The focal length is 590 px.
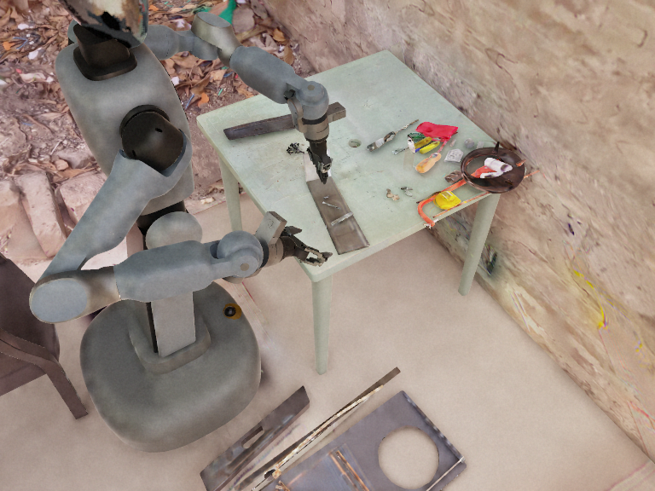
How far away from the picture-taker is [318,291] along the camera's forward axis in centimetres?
180.5

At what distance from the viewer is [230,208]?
236.6 cm

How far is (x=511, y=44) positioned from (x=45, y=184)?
195.0 cm

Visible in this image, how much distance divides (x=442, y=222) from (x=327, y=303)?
0.89 metres

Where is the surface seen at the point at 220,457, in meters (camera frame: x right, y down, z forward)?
(-0.353, 0.700, 1.962)

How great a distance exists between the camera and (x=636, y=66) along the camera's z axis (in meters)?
1.46

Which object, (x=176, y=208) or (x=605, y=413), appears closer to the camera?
(x=176, y=208)

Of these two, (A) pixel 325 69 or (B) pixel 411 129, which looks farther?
(A) pixel 325 69

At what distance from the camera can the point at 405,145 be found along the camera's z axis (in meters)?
1.98

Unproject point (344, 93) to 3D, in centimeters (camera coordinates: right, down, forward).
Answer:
(6.1, -55.6, 216.9)

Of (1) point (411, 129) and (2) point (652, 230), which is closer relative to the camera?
(2) point (652, 230)

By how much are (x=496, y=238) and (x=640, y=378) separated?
0.68 meters

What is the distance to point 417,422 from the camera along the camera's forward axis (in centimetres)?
207.9

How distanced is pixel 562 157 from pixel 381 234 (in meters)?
0.60

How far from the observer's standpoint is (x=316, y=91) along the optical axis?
1.52 meters

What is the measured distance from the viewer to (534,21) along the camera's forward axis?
1677mm

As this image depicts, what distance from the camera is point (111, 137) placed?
47.06 inches
